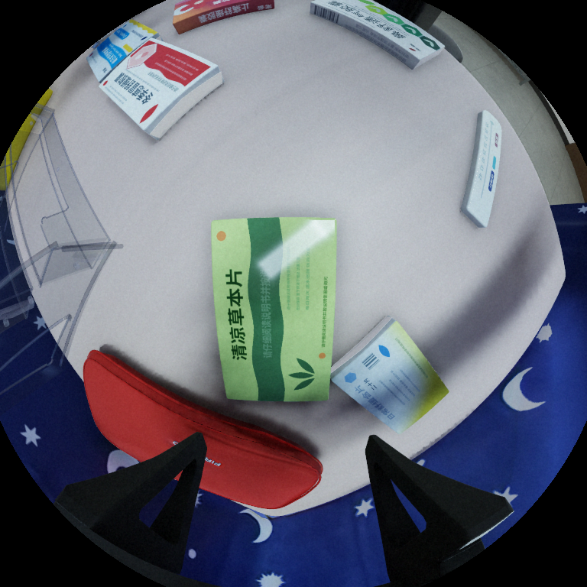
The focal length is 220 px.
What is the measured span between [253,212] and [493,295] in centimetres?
22.9

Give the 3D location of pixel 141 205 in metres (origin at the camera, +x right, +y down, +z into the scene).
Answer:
(-0.120, -0.070, 0.135)

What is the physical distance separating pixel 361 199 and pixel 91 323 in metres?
0.268

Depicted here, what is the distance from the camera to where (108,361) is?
138mm

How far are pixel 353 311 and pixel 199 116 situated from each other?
0.193 meters

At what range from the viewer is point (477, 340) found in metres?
0.161

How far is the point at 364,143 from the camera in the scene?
12.9cm

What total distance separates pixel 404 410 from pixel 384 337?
8.1 centimetres

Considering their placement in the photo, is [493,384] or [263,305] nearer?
[263,305]

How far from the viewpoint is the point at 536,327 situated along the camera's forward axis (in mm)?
163

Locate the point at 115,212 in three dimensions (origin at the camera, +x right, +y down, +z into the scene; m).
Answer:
(-0.152, -0.069, 0.135)

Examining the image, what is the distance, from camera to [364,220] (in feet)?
0.462

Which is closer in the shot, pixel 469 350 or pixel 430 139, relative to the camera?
pixel 430 139

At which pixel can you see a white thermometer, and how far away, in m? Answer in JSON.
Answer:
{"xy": [487, 135], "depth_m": 0.111}

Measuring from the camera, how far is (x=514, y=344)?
0.165 metres

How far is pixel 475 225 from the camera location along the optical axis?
14.0cm

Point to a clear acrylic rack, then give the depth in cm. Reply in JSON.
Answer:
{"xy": [57, 222], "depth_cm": 8.5}

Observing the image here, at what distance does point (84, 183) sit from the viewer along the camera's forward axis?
0.416 ft
